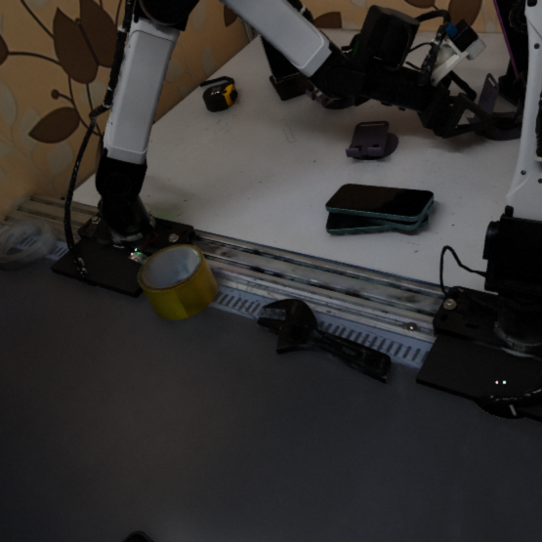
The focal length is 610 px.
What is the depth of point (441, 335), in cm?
69.7
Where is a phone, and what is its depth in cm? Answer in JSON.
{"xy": [374, 202], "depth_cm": 86.8}
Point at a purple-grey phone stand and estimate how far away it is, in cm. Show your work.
Position in the image: (385, 145)
Endpoints: (351, 140), (398, 140)
Size in pixels = 398 - 351 = 47 px
Physical size ≈ 8.0 cm
Depth = focal length × physical size / size in pixels = 610 × 8.0 / 47 = 103.8 cm
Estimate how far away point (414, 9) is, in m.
1.321
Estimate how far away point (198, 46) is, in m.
1.412
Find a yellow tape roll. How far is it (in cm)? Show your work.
Position in the image: (190, 261)
Endpoints: (147, 297), (208, 266)
Size in pixels = √((208 - 147)² + (297 - 266)²) = 68 px
Physical size ≈ 8.9 cm
Depth = focal length × physical size / size in pixels = 610 × 8.9 / 68 = 79.8 cm
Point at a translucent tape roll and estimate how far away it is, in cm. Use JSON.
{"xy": [48, 239], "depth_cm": 98.3}
